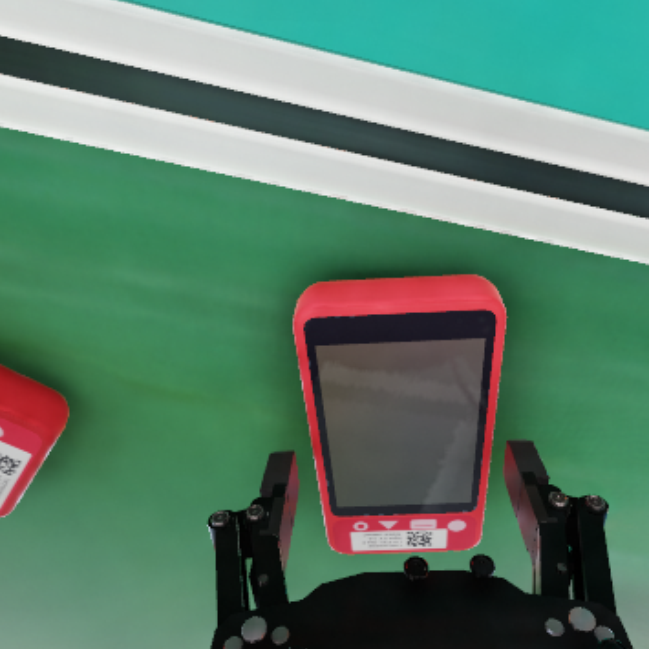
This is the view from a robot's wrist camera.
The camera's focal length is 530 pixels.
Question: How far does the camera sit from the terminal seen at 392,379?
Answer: Approximately 6.4 in.

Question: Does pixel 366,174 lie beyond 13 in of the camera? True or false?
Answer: False.

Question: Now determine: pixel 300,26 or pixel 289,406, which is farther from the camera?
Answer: Pixel 289,406.

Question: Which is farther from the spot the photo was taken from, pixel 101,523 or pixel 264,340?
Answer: Pixel 101,523.

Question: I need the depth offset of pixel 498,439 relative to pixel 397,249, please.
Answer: Approximately 1.6 in.

